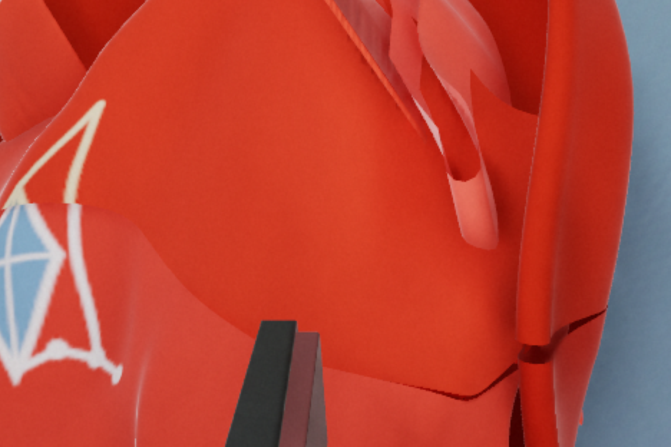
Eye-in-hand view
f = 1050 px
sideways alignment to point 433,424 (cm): 1 to the left
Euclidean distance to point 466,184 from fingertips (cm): 7
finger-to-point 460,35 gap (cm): 11
